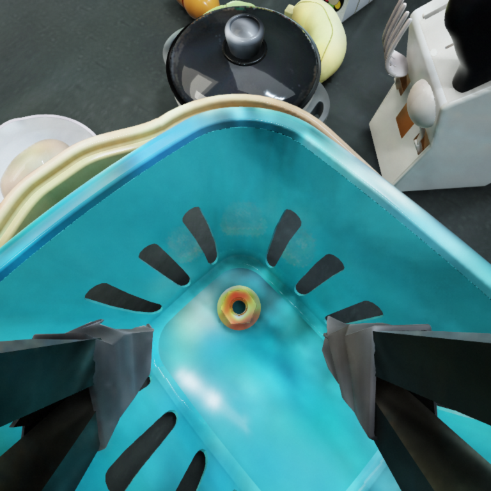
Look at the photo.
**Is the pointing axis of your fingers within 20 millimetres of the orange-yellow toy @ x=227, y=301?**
no

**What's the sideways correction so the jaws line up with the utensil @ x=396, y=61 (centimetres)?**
right by 10.4 centimetres

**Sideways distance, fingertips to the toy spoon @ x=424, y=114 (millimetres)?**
right by 102 millimetres

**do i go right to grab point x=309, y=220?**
yes

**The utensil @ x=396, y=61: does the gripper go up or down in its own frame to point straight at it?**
up

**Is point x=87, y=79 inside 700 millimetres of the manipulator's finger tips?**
yes

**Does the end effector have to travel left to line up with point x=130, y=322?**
yes

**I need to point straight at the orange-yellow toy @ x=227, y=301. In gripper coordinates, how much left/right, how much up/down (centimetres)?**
left by 1.1 centimetres, down by 3.0 centimetres

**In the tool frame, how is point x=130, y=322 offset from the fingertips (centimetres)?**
left by 7.5 centimetres, down by 3.7 centimetres, forward by 9.0 centimetres

